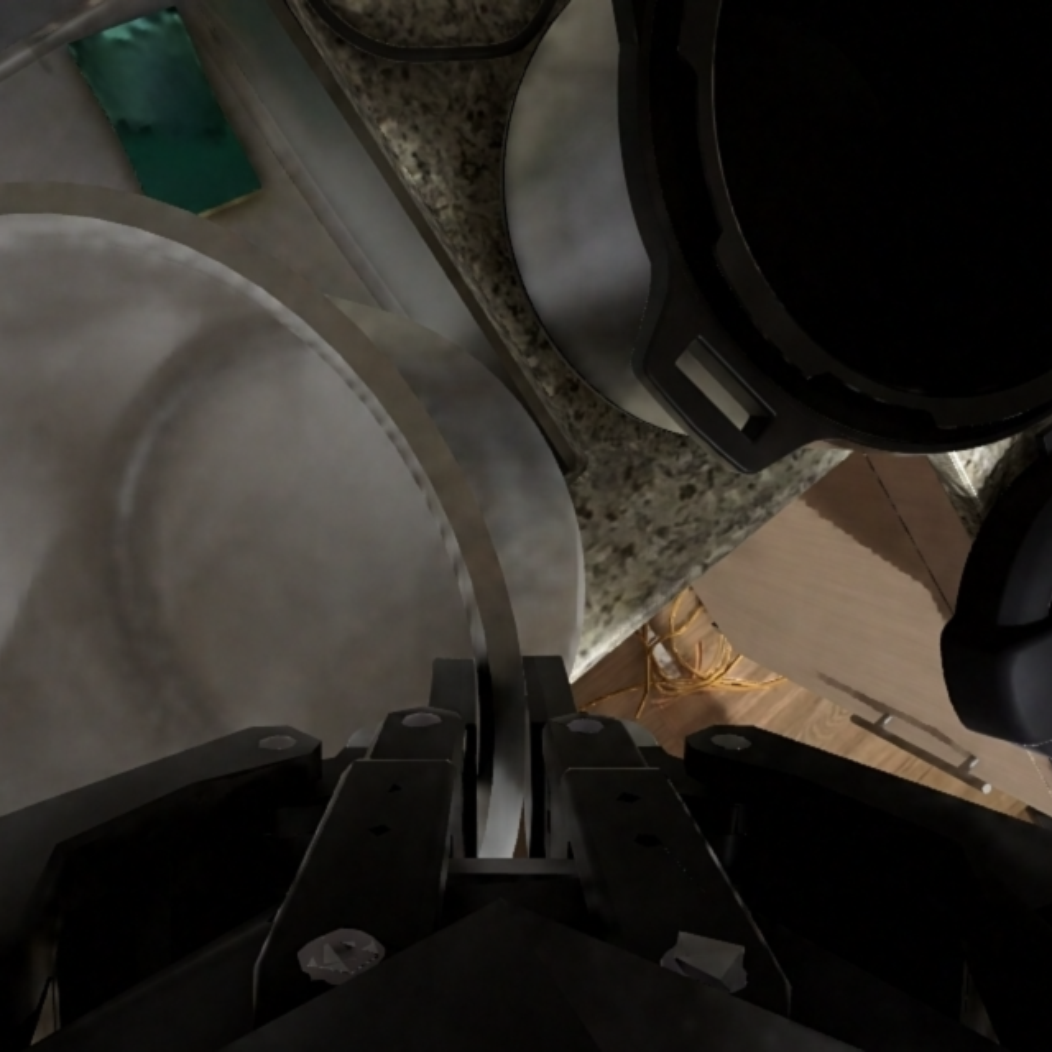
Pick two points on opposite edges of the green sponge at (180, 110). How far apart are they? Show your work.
True size: about 6.2 cm
Opposite edges: (120, 139), (213, 95)
Size in pixels = sqrt((213 - 120)^2 + (139 - 95)^2) = 103 px
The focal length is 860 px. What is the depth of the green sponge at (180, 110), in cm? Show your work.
Depth = focal length * true size / size in pixels = 860 * 6.2 / 103 = 51.8 cm
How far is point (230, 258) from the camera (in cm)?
14.9
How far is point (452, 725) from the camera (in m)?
0.116
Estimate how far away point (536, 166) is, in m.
0.352
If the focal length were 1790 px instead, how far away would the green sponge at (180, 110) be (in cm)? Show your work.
Depth = focal length * true size / size in pixels = 1790 * 6.2 / 103 = 107.7 cm
